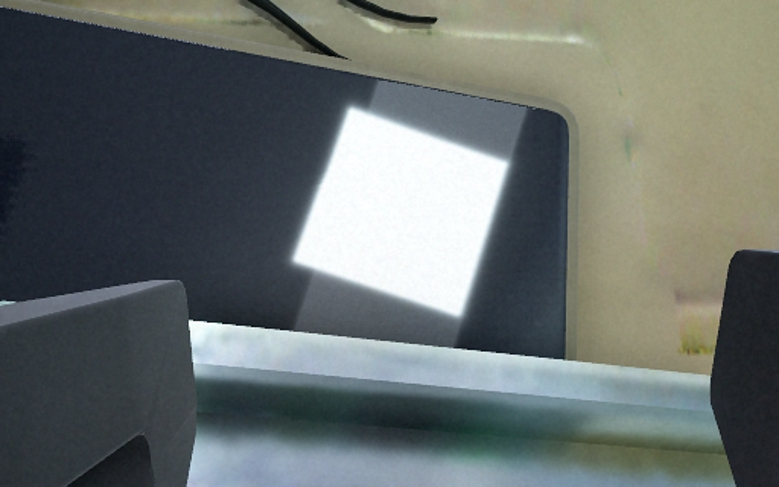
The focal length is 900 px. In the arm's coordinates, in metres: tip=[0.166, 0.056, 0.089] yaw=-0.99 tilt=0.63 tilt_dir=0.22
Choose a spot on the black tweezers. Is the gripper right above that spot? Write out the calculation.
Black tweezers: pixel (314, 43)
Going straight down, the gripper lands at: (288, 379)
Gap right in the picture ~ 0.007 m
Gap up in the picture ~ 0.074 m
Picture right, in the arm's axes = (cos(yaw), sin(yaw)) = (cos(-0.99), sin(-0.99)) = (0.549, -0.836)
Picture up, in the arm's axes = (-sin(yaw), cos(yaw)) = (0.836, 0.549)
Move = gap right * picture right + gap up * picture up = 0.007 * (0.549, -0.836) + 0.074 * (0.836, 0.549) = (0.066, 0.035) m
Target = tip + move = (0.166, 0.056) + (0.066, 0.035) = (0.232, 0.091) m
Length of the move = sqrt(0.066**2 + 0.035**2) = 0.075 m
Lined up (within 0.02 m)? 0.075 >= 0.02, so no
